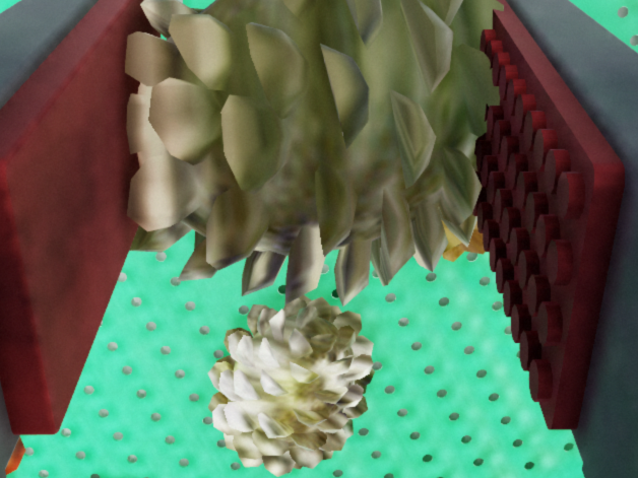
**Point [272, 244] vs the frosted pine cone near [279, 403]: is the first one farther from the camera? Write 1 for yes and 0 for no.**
0

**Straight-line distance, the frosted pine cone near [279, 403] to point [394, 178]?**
12.5 cm

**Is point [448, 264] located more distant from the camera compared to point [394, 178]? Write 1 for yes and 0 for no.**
1

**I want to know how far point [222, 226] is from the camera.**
8.6 cm

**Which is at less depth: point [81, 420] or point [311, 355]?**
point [311, 355]

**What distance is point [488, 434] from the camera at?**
23.3 cm

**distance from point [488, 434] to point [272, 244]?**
15.7 cm

